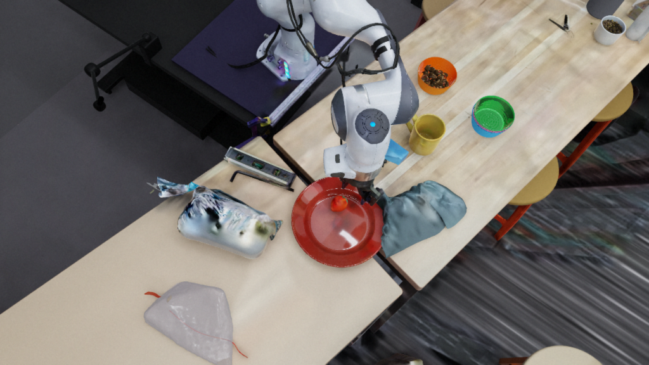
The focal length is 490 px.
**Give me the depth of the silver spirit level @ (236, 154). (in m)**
1.38m

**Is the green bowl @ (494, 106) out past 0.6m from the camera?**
yes

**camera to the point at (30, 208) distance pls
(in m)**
2.28m

